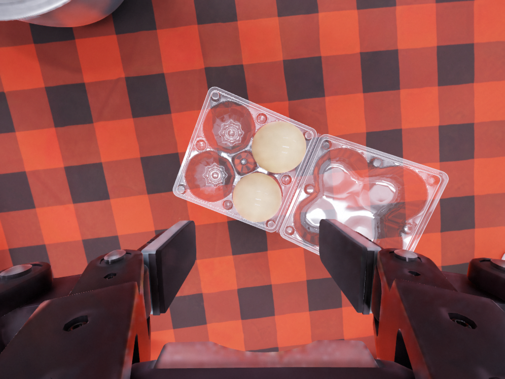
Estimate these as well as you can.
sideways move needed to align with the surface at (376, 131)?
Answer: 13.2 cm right
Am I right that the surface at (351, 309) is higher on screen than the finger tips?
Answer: No
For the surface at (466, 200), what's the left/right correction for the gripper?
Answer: 24.2 cm right
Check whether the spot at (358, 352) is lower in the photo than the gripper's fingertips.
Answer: Yes
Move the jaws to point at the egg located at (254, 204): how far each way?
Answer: 0.0 cm left; 0.9 cm up
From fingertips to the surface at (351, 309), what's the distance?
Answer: Around 21.1 cm
